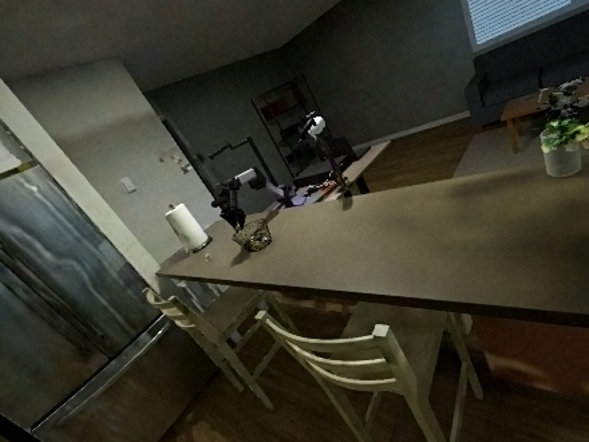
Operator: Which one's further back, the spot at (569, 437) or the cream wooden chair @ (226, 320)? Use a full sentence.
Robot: Looking at the spot at (569, 437) and the cream wooden chair @ (226, 320), the one further back is the cream wooden chair @ (226, 320).
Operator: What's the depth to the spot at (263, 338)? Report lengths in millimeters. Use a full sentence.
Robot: The distance between the lens and the spot at (263, 338) is 2378 millimeters.
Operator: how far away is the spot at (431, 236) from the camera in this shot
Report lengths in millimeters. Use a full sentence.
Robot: In this image, the depth of the spot at (431, 236) is roughly 877 millimeters.
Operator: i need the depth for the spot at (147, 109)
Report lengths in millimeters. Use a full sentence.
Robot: From the look of it, the spot at (147, 109) is 2804 millimeters from the camera.
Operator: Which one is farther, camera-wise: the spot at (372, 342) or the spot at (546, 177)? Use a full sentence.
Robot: Comparing the spot at (546, 177) and the spot at (372, 342), the more distant object is the spot at (546, 177).
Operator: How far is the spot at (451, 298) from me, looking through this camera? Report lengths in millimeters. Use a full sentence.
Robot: The spot at (451, 298) appears at a camera distance of 648 millimeters.
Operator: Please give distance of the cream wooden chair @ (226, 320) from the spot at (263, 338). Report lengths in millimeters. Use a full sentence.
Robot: The straight-line distance between the cream wooden chair @ (226, 320) and the spot at (263, 338) is 828 millimeters.
